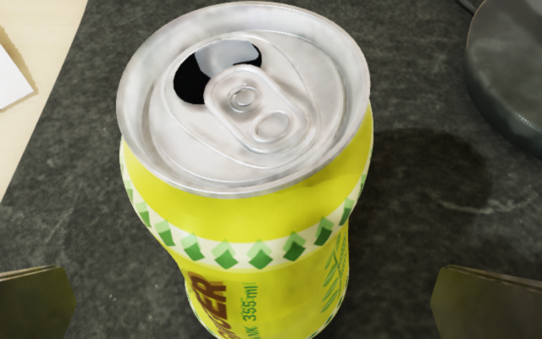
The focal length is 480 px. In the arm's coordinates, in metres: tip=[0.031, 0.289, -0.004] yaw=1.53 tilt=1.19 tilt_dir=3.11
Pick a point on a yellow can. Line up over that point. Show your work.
Yellow can: at (281, 90)
Where the gripper would land: (259, 318)
Gap right in the image ≈ 0.006 m
Gap up in the image ≈ 0.037 m
Image right, in the arm's axes = (cos(yaw), sin(yaw)) = (cos(1.53), sin(1.53)) = (0.041, 0.999)
Image up, in the arm's axes = (-sin(yaw), cos(yaw)) = (-0.999, 0.041)
Move = gap right · image right + gap up · image up = 0.006 · (0.041, 0.999) + 0.037 · (-0.999, 0.041) = (-0.037, 0.008) m
New position = tip + move = (0.031, 0.289) + (-0.037, 0.008) = (-0.006, 0.297) m
Length of the move = √((-0.037)² + 0.008²) = 0.038 m
Already lined up (within 0.02 m)? 0.038 ≥ 0.02, so no
